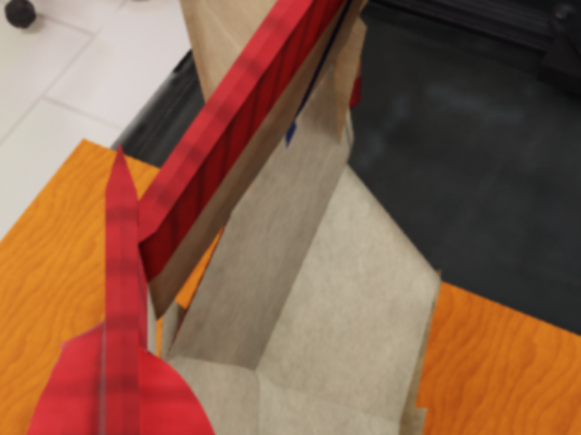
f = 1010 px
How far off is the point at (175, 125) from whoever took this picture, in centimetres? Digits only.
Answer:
67.2
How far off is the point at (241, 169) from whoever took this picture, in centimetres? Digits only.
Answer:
17.9
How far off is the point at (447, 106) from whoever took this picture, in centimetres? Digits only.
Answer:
67.5
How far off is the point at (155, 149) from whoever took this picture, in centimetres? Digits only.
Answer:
66.0
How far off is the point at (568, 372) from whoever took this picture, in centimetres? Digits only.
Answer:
45.7
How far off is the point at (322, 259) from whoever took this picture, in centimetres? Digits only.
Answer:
30.3
